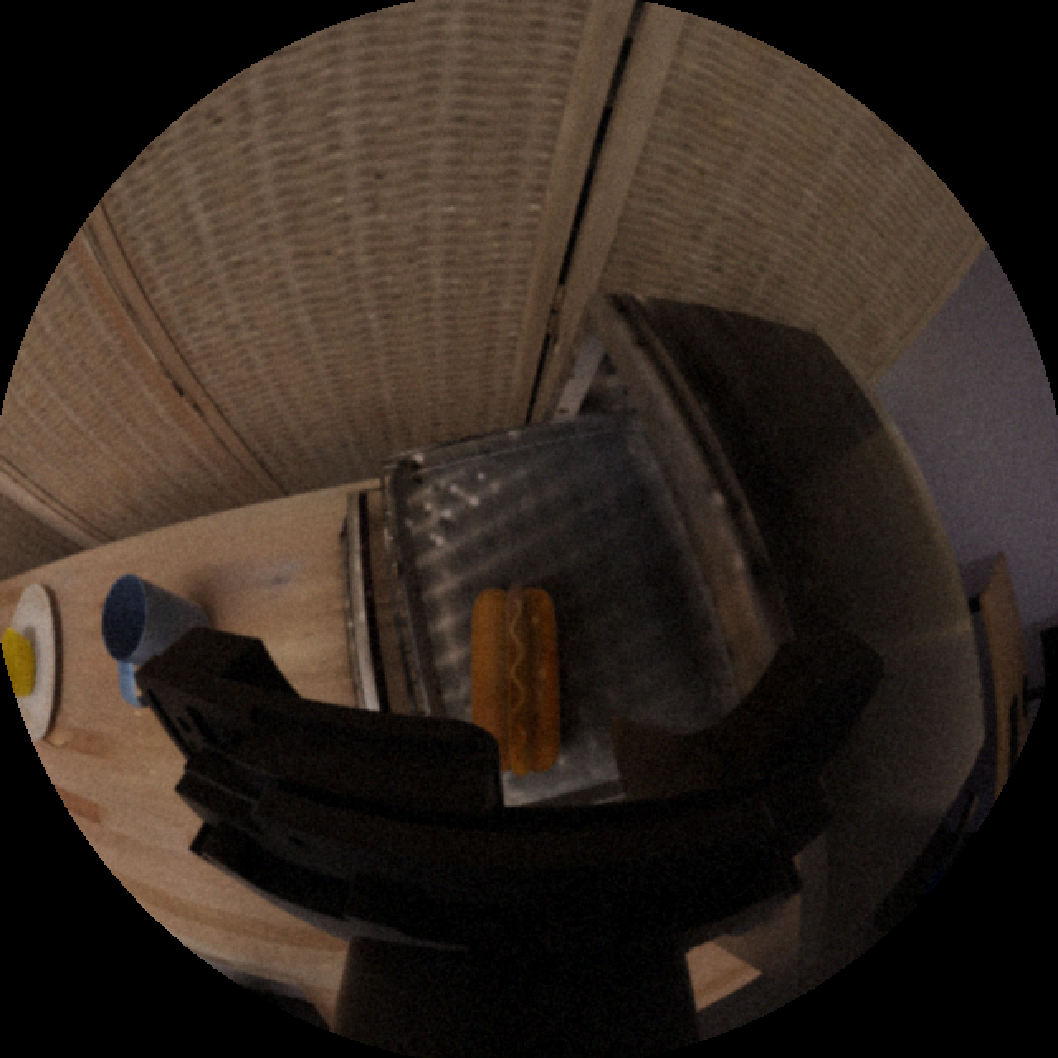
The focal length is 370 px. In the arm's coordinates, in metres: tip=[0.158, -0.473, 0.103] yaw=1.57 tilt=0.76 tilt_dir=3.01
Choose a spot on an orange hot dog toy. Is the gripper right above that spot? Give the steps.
Orange hot dog toy: pixel (509, 700)
Going straight down, the gripper lands at: (517, 720)
Offset right in the image ≈ -0.004 m
Offset up in the image ≈ 0.010 m
Image right, in the arm's axes = (cos(yaw), sin(yaw)) = (cos(1.57), sin(1.57)) = (0.001, 1.000)
Image up, in the arm's axes = (-sin(yaw), cos(yaw)) = (-1.000, 0.001)
Move = offset right × image right + offset up × image up = -0.004 × (0.001, 1.000) + 0.010 × (-1.000, 0.001) = (-0.010, -0.004) m
New position = tip + move = (0.158, -0.473) + (-0.010, -0.004) = (0.148, -0.477) m
Length of the move = √((-0.010)² + (-0.004)²) = 0.011 m
Lined up (within 0.02 m)? 0.011 < 0.02, so yes
